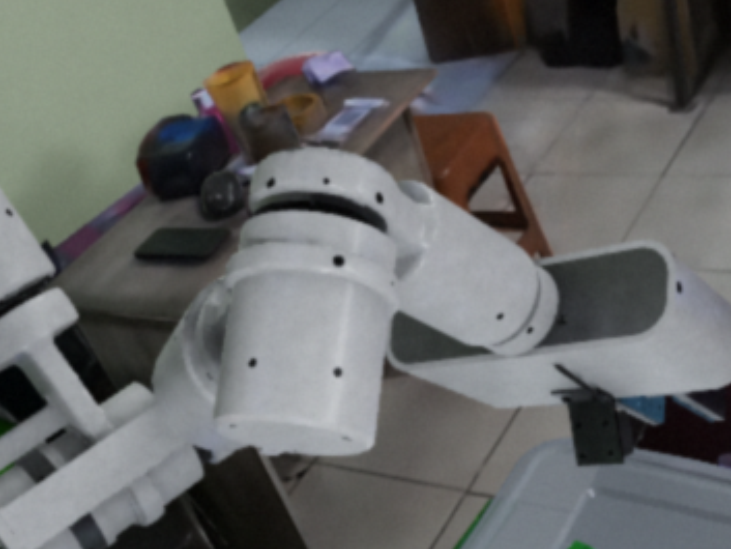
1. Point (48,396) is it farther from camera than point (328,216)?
yes
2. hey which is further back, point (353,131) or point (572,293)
point (353,131)
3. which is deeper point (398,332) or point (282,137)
point (282,137)
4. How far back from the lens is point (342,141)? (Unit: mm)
2028 millimetres
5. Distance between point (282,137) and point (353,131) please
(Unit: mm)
177 millimetres
